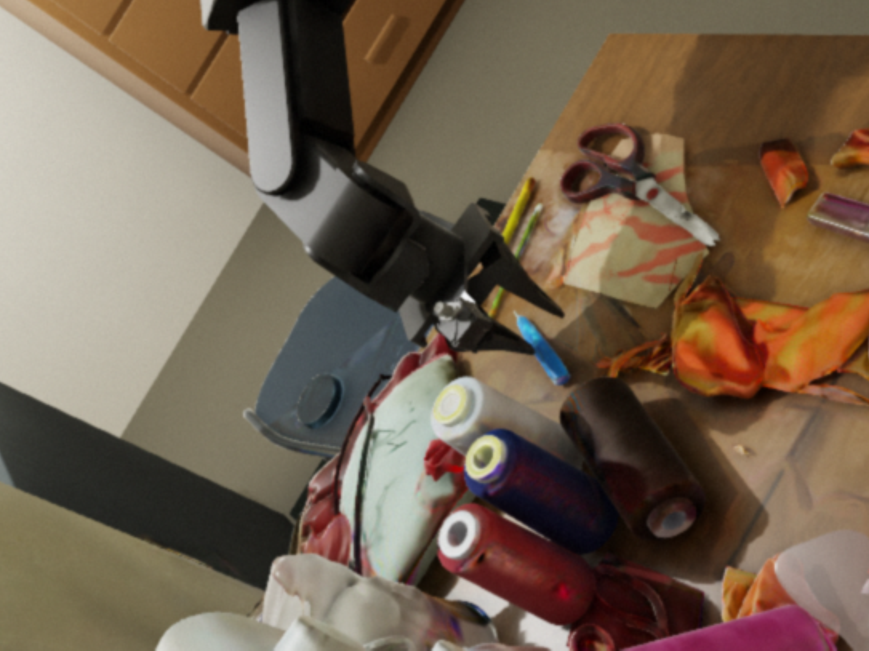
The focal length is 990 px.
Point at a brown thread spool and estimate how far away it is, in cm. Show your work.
Location: (629, 451)
Edge pixels: (582, 383), (681, 532)
Size in pixels = √((681 - 582)² + (532 - 383)²) = 179 px
Actual size ≈ 11.4 cm
Depth = focal length × actual size / size in pixels = 990 × 11.4 / 179 = 63.1 cm
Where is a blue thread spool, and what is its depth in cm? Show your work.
Location: (572, 514)
Edge pixels: (522, 524), (560, 458)
Size in pixels = √((560 - 522)² + (524 - 458)²) = 76 px
Actual size ≈ 4.9 cm
Depth = focal length × actual size / size in pixels = 990 × 4.9 / 76 = 63.8 cm
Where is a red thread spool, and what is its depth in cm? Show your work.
Location: (492, 543)
Edge pixels: (499, 596), (532, 532)
Size in pixels = √((532 - 499)² + (596 - 532)²) = 72 px
Actual size ≈ 4.5 cm
Depth = focal length × actual size / size in pixels = 990 × 4.5 / 72 = 61.9 cm
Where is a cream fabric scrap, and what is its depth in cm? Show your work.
Location: (623, 263)
Edge pixels: (613, 297), (657, 211)
Size in pixels = √((657 - 613)² + (297 - 211)²) = 97 px
Actual size ≈ 7.6 cm
Depth = focal length × actual size / size in pixels = 990 × 7.6 / 97 = 77.6 cm
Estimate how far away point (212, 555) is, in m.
1.564
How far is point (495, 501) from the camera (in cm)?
61.3
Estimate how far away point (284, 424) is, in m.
1.159
